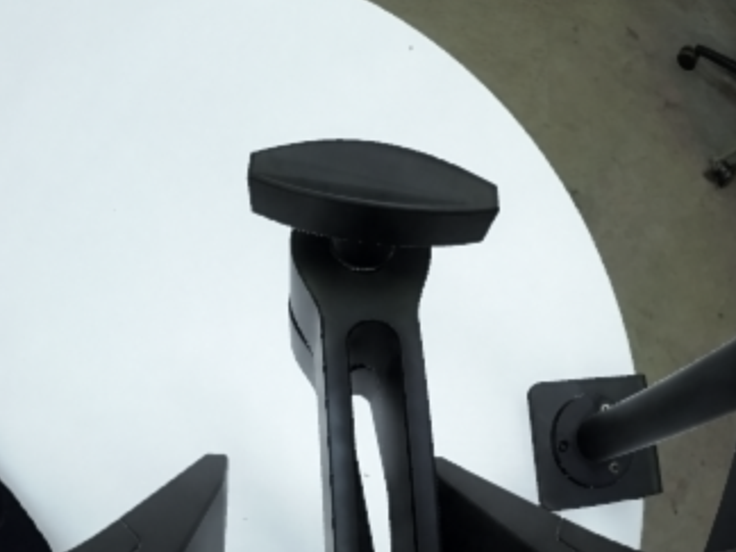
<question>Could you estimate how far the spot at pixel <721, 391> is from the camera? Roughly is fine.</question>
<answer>about 21 cm</answer>
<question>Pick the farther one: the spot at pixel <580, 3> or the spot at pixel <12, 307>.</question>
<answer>the spot at pixel <580, 3></answer>
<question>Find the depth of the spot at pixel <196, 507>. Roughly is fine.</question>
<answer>about 8 cm</answer>
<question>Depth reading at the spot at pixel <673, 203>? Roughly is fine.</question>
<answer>about 133 cm</answer>
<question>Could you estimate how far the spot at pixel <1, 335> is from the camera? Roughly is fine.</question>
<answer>about 33 cm</answer>
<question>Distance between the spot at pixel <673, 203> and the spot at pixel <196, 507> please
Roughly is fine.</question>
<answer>about 148 cm</answer>
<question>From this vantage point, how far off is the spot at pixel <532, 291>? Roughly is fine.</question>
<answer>about 39 cm</answer>
